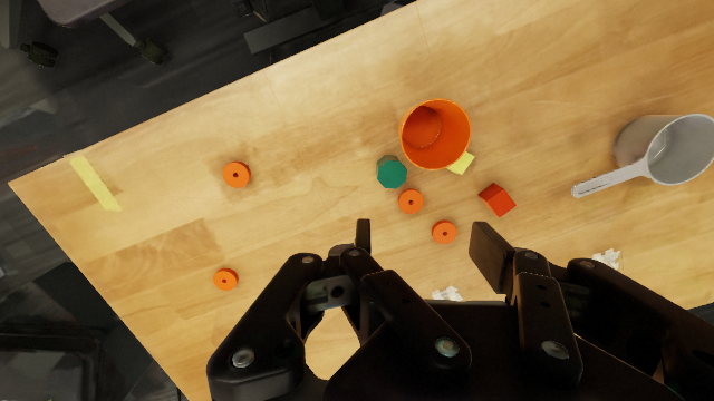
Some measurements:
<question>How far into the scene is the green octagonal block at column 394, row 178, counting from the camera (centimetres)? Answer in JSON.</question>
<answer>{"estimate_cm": 38.5}</answer>
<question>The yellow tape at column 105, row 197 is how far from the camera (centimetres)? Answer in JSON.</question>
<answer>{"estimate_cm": 43.0}</answer>
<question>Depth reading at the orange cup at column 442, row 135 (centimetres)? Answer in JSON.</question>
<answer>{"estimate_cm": 38.9}</answer>
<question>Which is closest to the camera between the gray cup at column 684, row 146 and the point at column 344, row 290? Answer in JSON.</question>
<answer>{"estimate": "point at column 344, row 290"}</answer>
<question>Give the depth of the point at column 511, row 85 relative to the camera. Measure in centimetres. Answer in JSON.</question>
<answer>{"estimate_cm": 38.3}</answer>
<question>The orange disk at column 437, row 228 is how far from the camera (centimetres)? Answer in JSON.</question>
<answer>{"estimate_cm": 44.1}</answer>
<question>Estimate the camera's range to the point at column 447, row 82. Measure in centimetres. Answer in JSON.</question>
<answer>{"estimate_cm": 38.1}</answer>
